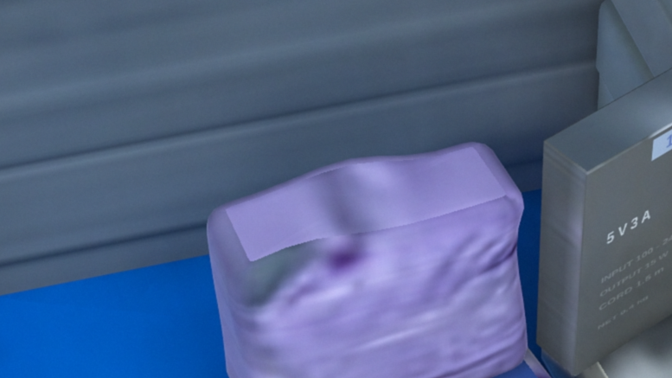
The estimated depth of the grey cardboard box at (604, 253) from the camera is 113.8 cm.
The purple bag at (382, 263) lies at roughly 109.6 cm from the camera.
The distance between the lens and the surface at (304, 348) is 111.6 cm.
The actual distance between the purple bag at (382, 263) and the grey cardboard box at (604, 253) is close to 14.8 cm.
